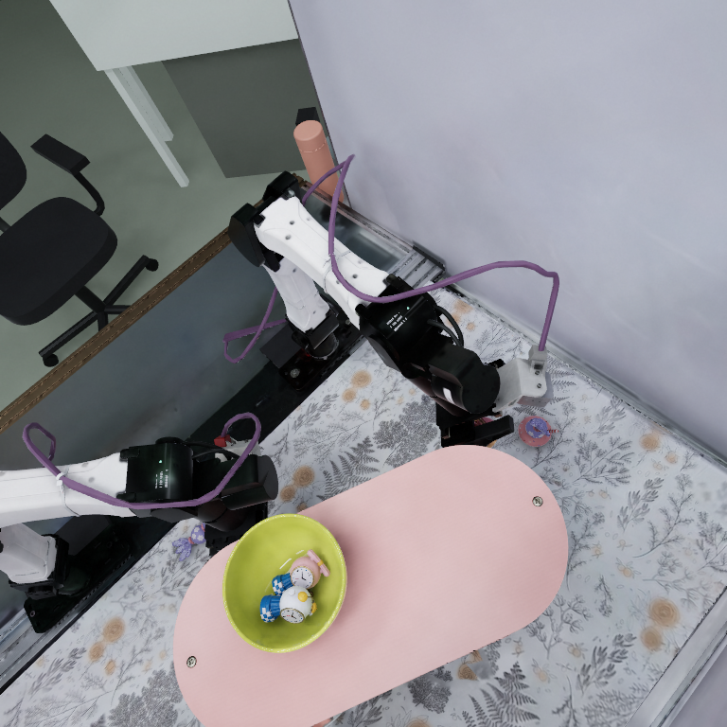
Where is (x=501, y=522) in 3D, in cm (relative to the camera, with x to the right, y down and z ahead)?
(13.3, 15.3, 50.0)

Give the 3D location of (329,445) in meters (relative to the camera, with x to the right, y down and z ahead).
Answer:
(-0.063, 0.153, 0.967)

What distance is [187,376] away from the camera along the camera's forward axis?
1.112m

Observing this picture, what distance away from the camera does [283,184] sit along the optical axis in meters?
0.632

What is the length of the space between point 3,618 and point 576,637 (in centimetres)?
98.4

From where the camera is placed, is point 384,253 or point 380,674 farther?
point 384,253

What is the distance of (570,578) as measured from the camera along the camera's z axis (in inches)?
30.93

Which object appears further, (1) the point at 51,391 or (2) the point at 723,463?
(1) the point at 51,391

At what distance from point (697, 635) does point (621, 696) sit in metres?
0.142

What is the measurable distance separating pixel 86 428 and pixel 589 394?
1.010 metres

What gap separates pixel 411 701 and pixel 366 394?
50.3 centimetres

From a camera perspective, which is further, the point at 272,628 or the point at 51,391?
the point at 51,391

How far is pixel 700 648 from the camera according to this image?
72.6cm

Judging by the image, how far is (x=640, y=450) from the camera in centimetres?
85.3

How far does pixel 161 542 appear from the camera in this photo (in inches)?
37.11

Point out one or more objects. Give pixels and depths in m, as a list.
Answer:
- purple toy figurine [199,539]: 0.906 m
- salmon pink cylinder [310,143]: 1.208 m
- plastic toy [530,432]: 0.853 m

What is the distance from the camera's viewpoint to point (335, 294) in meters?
0.615

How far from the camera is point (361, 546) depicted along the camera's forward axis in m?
0.515
